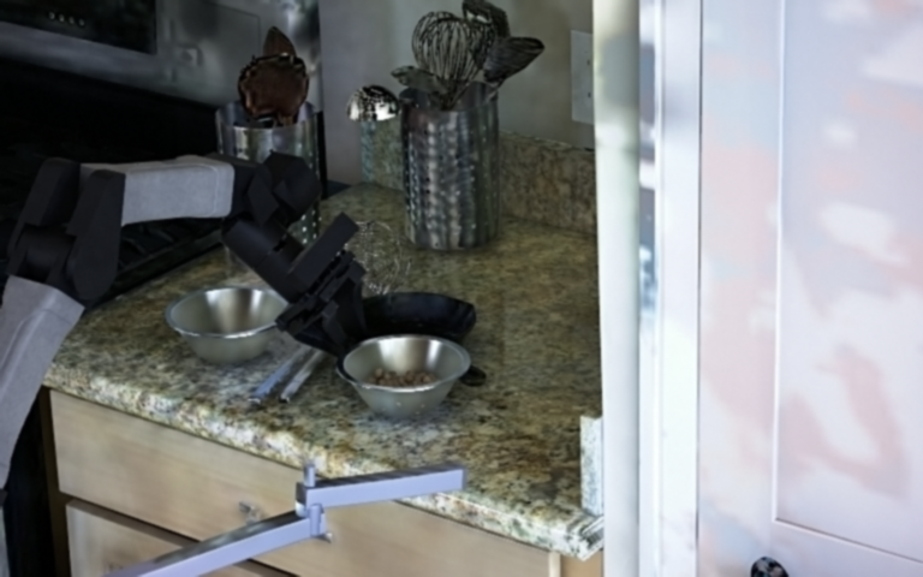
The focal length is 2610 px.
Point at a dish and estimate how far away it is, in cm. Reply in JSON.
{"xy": [357, 360], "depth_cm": 277.2}
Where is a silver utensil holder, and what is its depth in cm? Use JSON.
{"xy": [442, 236], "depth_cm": 313.9}
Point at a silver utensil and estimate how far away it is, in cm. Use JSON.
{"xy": [262, 390], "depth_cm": 276.6}
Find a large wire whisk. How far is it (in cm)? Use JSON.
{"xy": [450, 19], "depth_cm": 308.9}
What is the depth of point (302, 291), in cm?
270.1
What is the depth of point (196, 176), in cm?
264.6
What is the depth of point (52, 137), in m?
3.52
